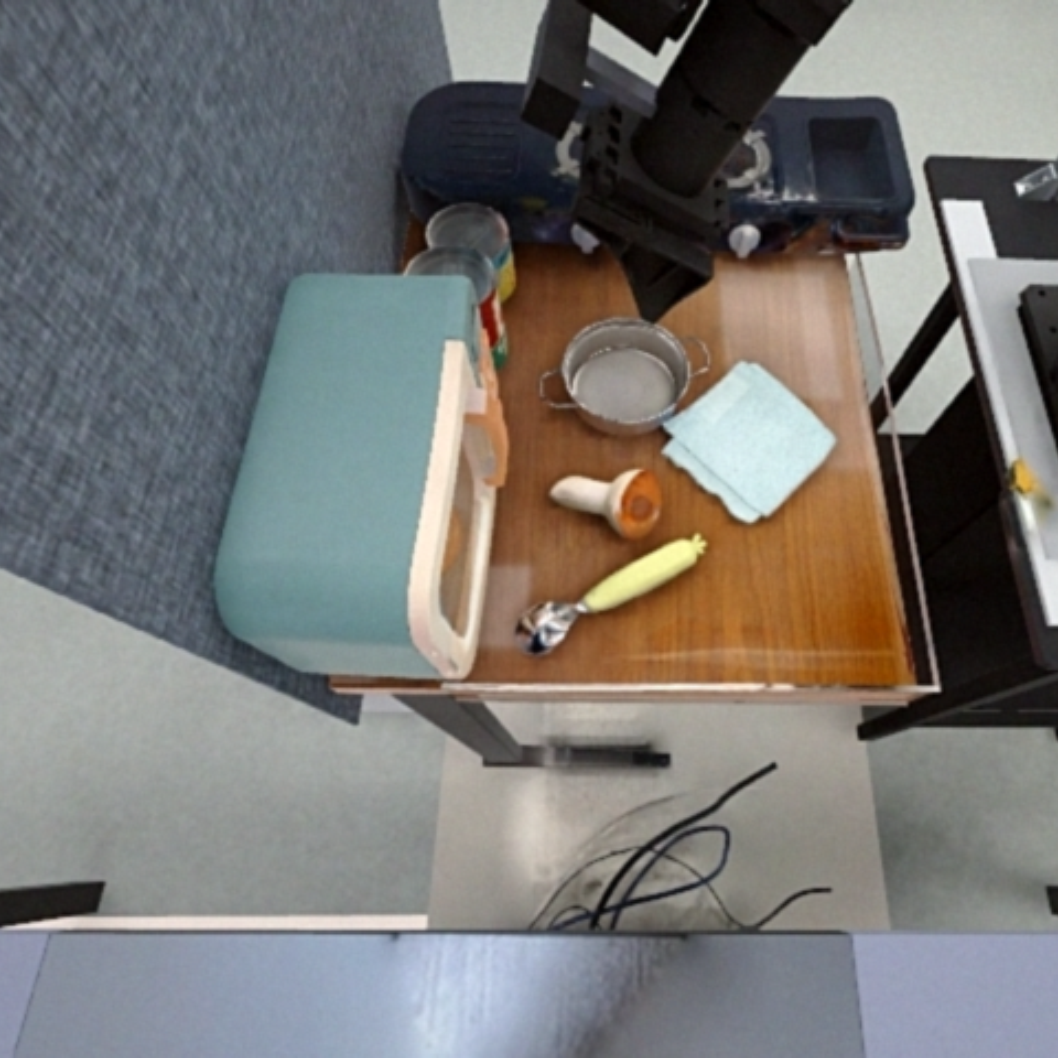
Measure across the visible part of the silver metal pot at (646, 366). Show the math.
Actual size ~ 10.0 cm
Edges: (568, 346), (680, 400)
Apparent size = sqrt((680 - 568)**2 + (400 - 346)**2) = 124 px
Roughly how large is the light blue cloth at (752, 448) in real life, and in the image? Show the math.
Actual size ~ 10.8 cm
Edges: (701, 397), (795, 491)
Apparent size = sqrt((795 - 701)**2 + (491 - 397)**2) = 133 px
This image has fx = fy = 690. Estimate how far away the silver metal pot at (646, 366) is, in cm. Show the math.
Distance from the camera = focal length * actual size / apparent size = 690 * 10.0 / 124 = 55.6 cm
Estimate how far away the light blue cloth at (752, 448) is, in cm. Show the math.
Distance from the camera = focal length * actual size / apparent size = 690 * 10.8 / 133 = 56.0 cm
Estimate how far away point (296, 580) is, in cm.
33.5
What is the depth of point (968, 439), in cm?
86.4
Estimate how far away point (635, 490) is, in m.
0.48
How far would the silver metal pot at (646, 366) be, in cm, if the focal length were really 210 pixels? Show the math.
Distance from the camera = focal length * actual size / apparent size = 210 * 10.0 / 124 = 16.9 cm
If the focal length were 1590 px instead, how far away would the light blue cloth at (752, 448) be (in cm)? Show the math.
Distance from the camera = focal length * actual size / apparent size = 1590 * 10.8 / 133 = 129.1 cm
